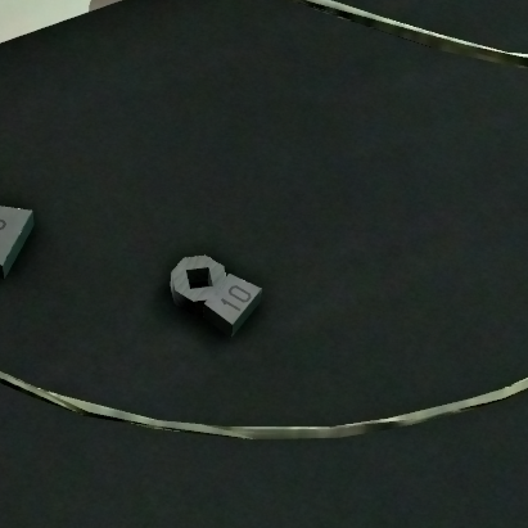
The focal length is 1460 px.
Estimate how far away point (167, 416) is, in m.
0.683
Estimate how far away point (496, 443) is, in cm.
69.5
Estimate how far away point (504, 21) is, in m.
0.835
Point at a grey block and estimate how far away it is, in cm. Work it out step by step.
Location: (235, 299)
Edges: (173, 269), (249, 315)
Size in pixels = √((249 − 173)² + (315 − 269)²) = 89 px
True size ≈ 4.3 cm
Depth = focal length × true size ÷ size in pixels = 1460 × 4.3 ÷ 89 = 70.5 cm
